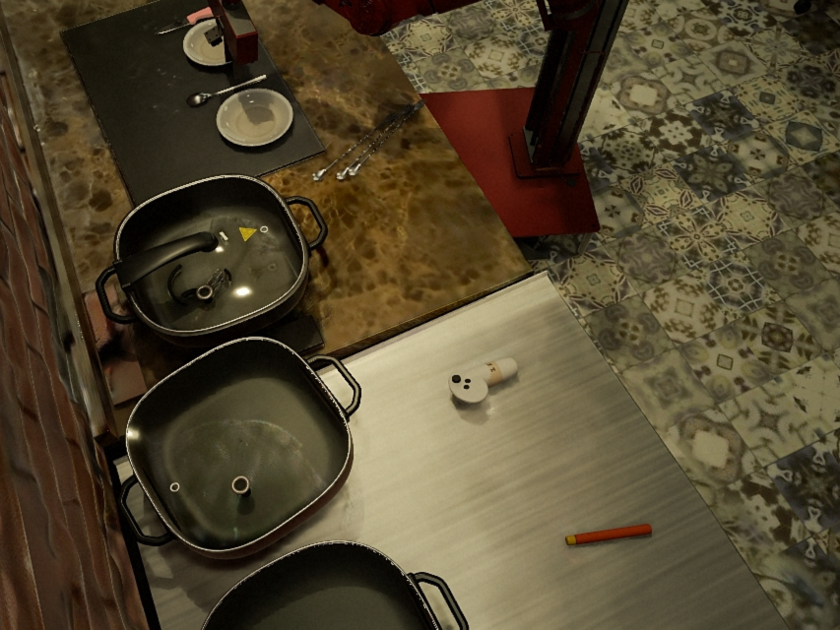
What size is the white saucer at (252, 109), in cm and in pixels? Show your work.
Real size ≈ 15.9 cm
Opposite edges: (216, 117), (292, 117)
Size in pixels = 292 − 216 = 76 px
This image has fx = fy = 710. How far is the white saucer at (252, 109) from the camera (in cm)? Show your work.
Distance from the camera = focal length × real size / size in pixels = 710 × 15.9 / 76 = 148.5 cm
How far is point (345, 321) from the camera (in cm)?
127.8
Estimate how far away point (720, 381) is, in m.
2.07
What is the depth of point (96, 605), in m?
0.84
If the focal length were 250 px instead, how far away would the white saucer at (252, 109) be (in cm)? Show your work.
Distance from the camera = focal length × real size / size in pixels = 250 × 15.9 / 76 = 52.3 cm
